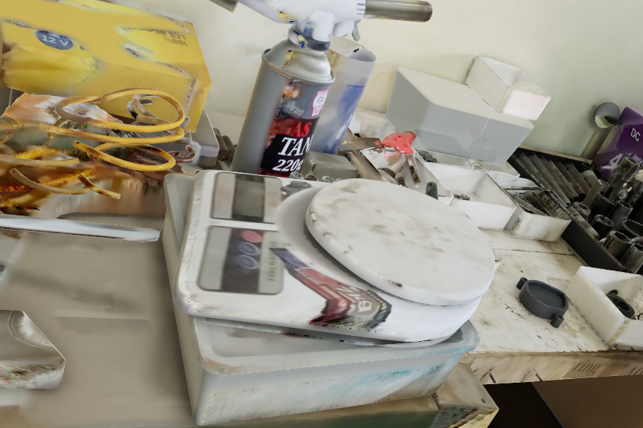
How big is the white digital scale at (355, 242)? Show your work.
Actual size: about 23.3 cm
Edge pixels: (184, 235), (493, 274)
Size in pixels = sqrt((493 - 184)^2 + (274 - 235)^2) = 311 px
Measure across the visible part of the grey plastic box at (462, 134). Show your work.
Actual size: about 19.6 cm
Edge pixels: (389, 101), (510, 155)
Size in pixels = sqrt((510 - 389)^2 + (155 - 101)^2) = 133 px
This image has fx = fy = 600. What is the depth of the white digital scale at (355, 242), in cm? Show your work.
Distance from the camera = focal length * actual size / size in pixels = 600 * 23.3 / 311 = 45.0 cm
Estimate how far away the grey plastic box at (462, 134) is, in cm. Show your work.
Distance from the camera = focal length * actual size / size in pixels = 600 * 19.6 / 133 = 88.4 cm
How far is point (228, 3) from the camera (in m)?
0.507
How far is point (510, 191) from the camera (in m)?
0.908
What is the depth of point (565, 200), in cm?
94.8
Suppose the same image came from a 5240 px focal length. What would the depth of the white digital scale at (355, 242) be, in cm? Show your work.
Distance from the camera = focal length * actual size / size in pixels = 5240 * 23.3 / 311 = 392.6 cm
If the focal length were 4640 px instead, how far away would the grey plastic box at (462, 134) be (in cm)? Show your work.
Distance from the camera = focal length * actual size / size in pixels = 4640 * 19.6 / 133 = 683.8 cm
